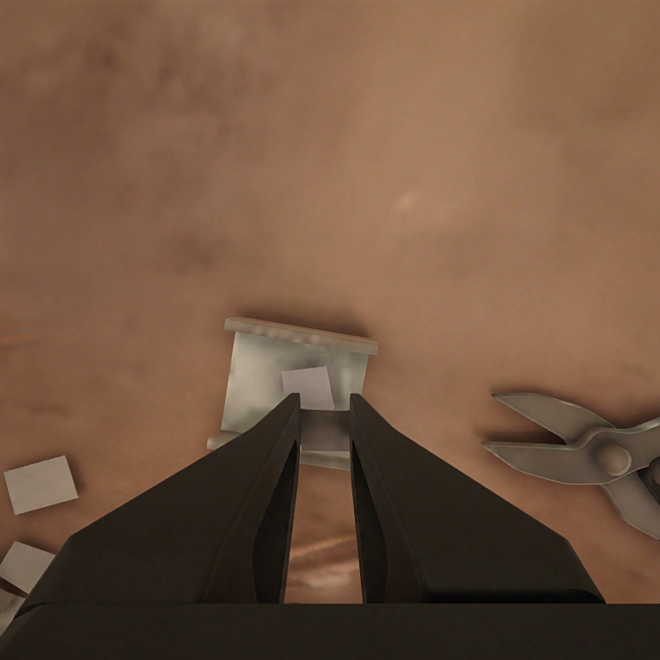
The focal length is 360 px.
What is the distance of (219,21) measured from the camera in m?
0.141

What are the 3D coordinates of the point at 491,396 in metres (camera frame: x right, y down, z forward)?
(0.070, 0.029, 0.157)

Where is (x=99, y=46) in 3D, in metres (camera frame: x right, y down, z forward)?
(-0.090, -0.110, 0.141)

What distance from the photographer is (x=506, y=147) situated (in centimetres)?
14.8

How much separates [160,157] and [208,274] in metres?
0.050

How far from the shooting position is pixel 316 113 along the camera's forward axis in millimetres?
145

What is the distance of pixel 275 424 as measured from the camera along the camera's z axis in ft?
0.271

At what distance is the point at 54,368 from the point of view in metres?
0.152

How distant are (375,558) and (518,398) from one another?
100 mm

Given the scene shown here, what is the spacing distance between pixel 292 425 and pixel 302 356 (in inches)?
2.39

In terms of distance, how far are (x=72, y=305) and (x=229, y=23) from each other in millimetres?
129

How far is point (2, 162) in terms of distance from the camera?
14.4cm

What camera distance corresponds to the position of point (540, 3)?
0.143 meters

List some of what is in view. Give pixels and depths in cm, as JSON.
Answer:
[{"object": "small rectangular scrap", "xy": [42, 476], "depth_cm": 15.3}]

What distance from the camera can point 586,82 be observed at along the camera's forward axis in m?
0.147
